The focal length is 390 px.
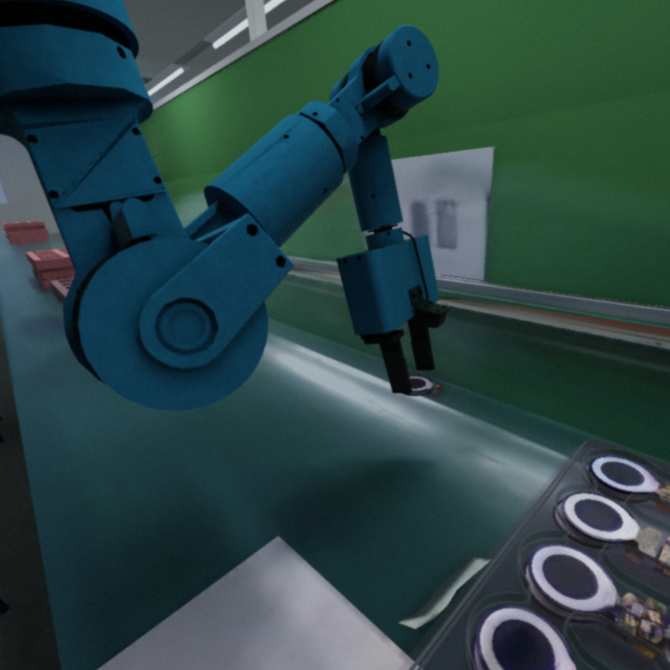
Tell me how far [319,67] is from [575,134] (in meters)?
0.69

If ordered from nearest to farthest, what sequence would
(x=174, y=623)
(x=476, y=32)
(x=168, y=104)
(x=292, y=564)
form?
(x=174, y=623) → (x=292, y=564) → (x=476, y=32) → (x=168, y=104)

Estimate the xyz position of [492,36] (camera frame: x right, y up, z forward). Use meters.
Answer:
(0.277, 0.516, 0.666)

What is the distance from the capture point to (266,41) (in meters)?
1.15

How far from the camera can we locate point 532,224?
68.8cm

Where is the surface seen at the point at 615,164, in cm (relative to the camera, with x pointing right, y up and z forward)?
(43.4, 26.2, 56.6)

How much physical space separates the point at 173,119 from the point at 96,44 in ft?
6.33

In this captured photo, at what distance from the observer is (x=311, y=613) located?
8.76 inches

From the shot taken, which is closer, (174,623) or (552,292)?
(174,623)

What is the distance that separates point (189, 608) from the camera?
0.23 m

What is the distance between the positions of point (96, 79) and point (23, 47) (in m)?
0.02

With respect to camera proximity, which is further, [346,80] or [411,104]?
[346,80]

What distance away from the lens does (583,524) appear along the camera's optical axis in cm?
23.4

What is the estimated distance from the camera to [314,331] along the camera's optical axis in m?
0.76

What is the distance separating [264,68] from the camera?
120.3 cm

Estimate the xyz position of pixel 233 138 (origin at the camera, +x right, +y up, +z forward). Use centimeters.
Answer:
(-34.9, 70.1, 145.2)

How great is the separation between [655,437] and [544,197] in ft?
1.51

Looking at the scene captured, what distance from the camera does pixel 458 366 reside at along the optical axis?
55.5 cm

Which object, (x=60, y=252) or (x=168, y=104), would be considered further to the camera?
(x=168, y=104)

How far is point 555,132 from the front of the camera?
2.042 feet

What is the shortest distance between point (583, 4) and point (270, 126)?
0.91 meters

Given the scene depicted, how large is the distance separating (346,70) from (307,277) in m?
0.56

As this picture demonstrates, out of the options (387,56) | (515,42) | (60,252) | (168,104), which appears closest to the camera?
(387,56)
